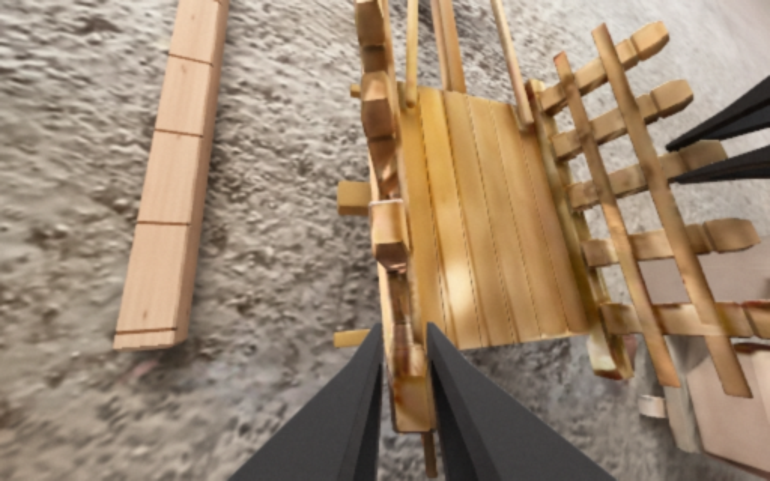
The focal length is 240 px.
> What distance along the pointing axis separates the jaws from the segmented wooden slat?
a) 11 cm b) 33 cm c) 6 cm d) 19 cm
a
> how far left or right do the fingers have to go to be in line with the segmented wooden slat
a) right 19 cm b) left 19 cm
b
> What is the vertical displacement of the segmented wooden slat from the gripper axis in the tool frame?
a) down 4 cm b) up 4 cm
b
